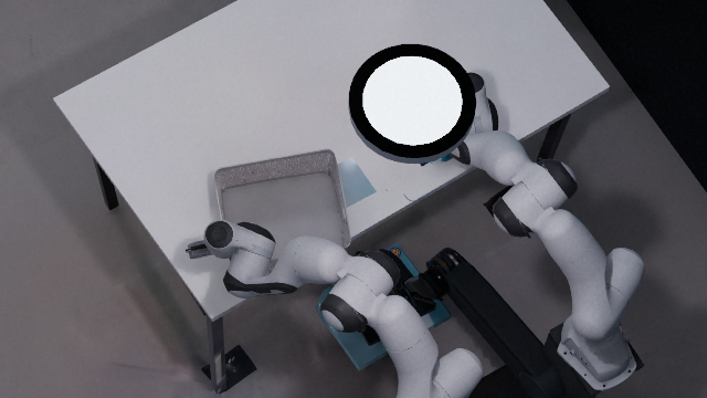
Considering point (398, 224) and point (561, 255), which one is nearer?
point (561, 255)

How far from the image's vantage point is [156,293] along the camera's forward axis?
521.8 centimetres

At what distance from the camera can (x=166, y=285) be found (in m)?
5.229

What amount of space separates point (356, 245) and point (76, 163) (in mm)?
963

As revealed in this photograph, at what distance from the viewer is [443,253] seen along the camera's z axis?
4727 millimetres

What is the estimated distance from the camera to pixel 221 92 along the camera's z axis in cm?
466.1

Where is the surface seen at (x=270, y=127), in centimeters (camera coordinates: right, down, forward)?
(-23.5, -20.1, 462.0)

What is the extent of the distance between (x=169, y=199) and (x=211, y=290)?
0.962 ft

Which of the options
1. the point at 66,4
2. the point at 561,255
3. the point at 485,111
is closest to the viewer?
the point at 561,255

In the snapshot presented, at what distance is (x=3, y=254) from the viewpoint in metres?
5.258

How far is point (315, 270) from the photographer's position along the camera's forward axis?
12.614 feet

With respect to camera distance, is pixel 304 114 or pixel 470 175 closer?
pixel 304 114

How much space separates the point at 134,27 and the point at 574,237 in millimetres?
2233

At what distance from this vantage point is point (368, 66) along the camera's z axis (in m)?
2.580

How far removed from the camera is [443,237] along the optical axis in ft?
17.450

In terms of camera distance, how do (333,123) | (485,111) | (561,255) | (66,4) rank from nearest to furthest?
(561,255), (485,111), (333,123), (66,4)

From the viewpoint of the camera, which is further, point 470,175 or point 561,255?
point 470,175

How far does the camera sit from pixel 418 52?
2.592m

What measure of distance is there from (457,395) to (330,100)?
3.590ft

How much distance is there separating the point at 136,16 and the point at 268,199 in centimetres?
135.6

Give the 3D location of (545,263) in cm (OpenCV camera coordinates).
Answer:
(61.9, 20.9, 529.1)

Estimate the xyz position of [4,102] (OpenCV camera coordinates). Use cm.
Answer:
(-116.5, -32.3, 547.3)

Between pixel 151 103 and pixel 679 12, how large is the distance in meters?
2.020
